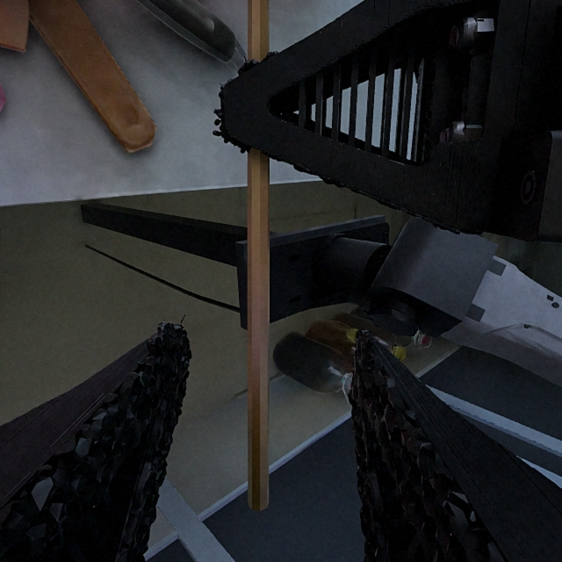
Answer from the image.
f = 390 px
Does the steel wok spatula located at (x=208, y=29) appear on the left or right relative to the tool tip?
left
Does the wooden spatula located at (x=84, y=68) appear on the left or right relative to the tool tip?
left
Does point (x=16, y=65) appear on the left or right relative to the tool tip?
left
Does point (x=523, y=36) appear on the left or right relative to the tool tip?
right
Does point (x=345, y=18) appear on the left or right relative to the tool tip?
right
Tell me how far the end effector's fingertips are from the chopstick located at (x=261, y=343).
roughly 1.2 in
